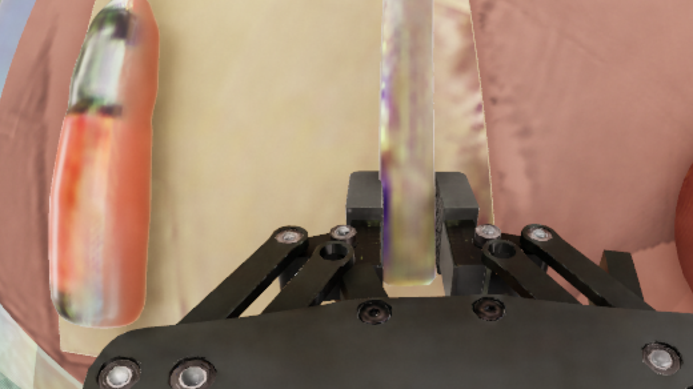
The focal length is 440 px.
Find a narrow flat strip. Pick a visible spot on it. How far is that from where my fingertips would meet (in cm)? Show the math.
Where the fingertips would meet: pixel (406, 203), depth ≈ 10.9 cm
Narrow flat strip: pixel (401, 197), depth ≈ 9.9 cm
Forward = object depth - fingertip depth = 9.9 - 10.9 = -1.0 cm
Right of the fingertips ≈ -0.2 cm
Down from the fingertips ≈ -0.2 cm
Distance = √(forward² + right² + down²) = √((-1.0)² + (-0.2)² + (-0.2)²) = 1.0 cm
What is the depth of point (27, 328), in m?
0.136
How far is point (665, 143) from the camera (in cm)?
13.5
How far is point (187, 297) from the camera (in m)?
0.137
